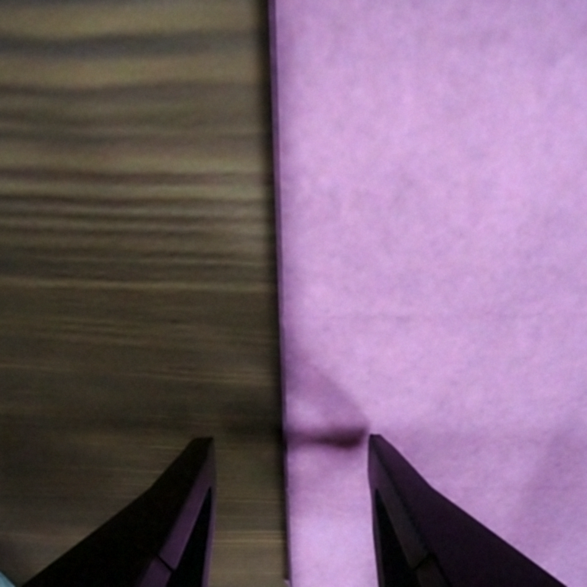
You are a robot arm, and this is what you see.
* **true distance pixel <570, 238> to pixel <539, 440>:** 0.073 m
* **depth at pixel <76, 48>:** 0.093 m
* **depth diff pixel <163, 268> - pixel <563, 169>:** 0.021 m
* **camera-nearest of pixel <570, 238> and pixel <539, 440>:** pixel <570, 238>
